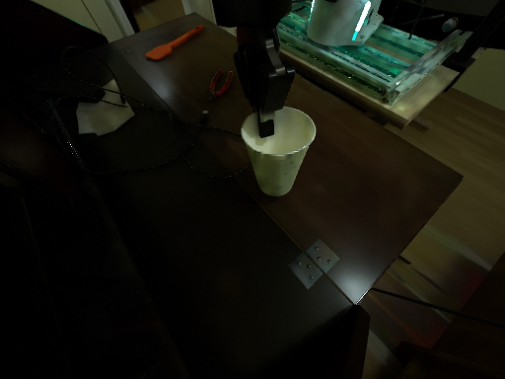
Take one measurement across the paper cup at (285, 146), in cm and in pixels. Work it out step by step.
Actual size ≈ 8.3 cm
Endpoints: (250, 159), (314, 137)
Size in pixels = √((314 − 250)² + (159 − 137)²) = 68 px
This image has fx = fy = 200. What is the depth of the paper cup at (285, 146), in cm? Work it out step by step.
Depth = focal length × actual size / size in pixels = 200 × 8.3 / 68 = 24.4 cm
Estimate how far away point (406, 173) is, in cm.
38.5
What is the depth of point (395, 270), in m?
1.026
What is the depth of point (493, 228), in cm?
110.4
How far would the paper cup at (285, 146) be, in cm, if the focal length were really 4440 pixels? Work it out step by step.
Depth = focal length × actual size / size in pixels = 4440 × 8.3 / 68 = 541.9 cm
